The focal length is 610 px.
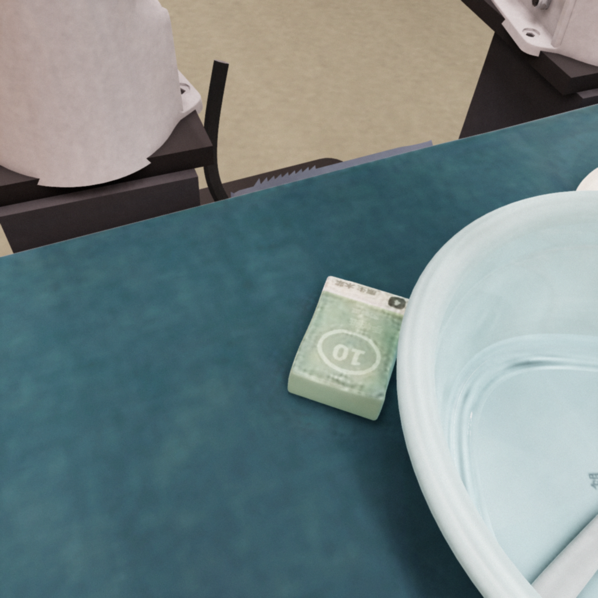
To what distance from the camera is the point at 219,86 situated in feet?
1.898

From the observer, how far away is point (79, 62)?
0.368m

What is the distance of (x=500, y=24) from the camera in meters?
0.607

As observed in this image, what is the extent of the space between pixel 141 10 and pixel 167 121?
7.8 centimetres

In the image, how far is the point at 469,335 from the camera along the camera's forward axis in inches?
13.24

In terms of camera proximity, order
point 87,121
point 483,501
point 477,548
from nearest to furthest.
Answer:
point 477,548 → point 483,501 → point 87,121

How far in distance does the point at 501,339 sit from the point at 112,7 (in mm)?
303

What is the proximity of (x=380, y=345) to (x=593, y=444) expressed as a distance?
0.413 feet

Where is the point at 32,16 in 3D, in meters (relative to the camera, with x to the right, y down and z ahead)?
(-0.149, -0.158, 0.341)

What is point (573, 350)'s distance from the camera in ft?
1.213

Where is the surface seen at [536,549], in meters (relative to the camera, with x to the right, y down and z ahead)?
(0.115, 0.121, 0.295)

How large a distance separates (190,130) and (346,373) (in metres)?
0.238

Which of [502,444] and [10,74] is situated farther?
[10,74]

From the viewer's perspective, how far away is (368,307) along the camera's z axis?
355 millimetres

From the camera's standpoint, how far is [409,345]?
255 mm

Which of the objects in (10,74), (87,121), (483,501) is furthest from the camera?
(87,121)

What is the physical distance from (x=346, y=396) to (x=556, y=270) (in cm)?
13.8

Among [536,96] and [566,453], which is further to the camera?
[536,96]

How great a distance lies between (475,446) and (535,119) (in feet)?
1.368

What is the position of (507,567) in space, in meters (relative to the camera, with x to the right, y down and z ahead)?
(0.070, 0.090, 0.204)

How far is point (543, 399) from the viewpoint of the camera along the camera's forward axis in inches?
13.63

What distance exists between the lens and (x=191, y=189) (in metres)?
0.461

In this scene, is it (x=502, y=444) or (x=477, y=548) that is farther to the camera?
(x=502, y=444)
